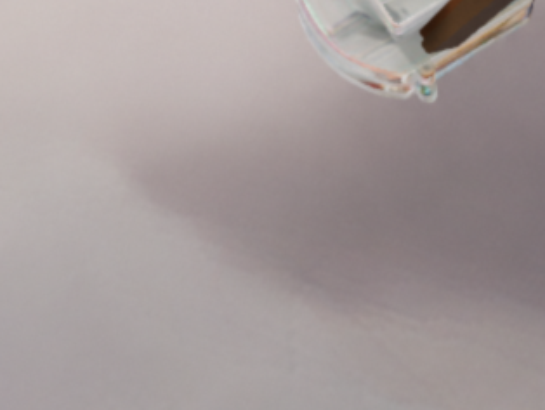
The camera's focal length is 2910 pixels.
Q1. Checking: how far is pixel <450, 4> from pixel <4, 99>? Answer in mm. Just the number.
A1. 173

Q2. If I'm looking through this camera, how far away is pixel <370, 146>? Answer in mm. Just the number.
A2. 906

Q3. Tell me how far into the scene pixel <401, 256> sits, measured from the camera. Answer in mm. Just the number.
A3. 895

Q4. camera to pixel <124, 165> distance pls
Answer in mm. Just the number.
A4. 909

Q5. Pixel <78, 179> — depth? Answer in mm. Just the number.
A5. 908

